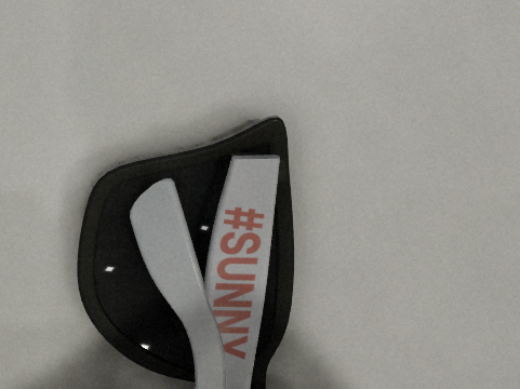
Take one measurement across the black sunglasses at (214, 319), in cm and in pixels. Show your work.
Physical size ≈ 4.7 cm
Opposite edges: (90, 319), (288, 319)
Size in pixels = 288 - 90 = 198 px
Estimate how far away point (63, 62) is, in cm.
15.4
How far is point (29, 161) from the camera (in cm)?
15.9
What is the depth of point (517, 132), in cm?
15.9
